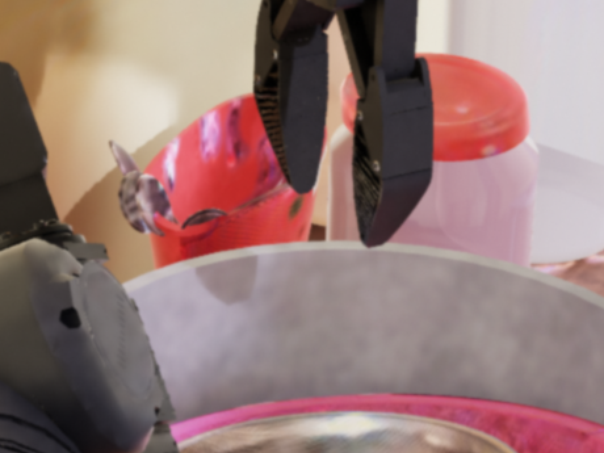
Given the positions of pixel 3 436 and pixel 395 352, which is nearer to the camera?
pixel 3 436

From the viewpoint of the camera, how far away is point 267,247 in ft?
4.55

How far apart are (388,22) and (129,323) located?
384 mm

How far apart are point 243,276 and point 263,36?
0.402 feet

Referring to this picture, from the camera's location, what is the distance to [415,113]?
1.26 meters

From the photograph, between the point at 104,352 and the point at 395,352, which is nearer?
the point at 104,352

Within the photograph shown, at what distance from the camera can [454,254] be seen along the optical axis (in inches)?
54.83

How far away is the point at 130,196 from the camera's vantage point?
4.853 feet

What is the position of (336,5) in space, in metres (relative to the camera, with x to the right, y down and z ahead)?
(0.015, -0.097, 1.240)

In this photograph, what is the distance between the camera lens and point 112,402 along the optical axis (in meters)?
0.86

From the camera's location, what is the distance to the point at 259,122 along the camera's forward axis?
160.7cm

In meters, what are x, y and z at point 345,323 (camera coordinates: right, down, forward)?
(0.022, 0.048, 1.403)

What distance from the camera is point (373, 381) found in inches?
55.46

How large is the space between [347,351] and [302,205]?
151 millimetres

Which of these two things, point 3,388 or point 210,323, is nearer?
point 3,388

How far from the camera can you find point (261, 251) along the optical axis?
1.38 metres

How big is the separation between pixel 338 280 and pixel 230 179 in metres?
0.23
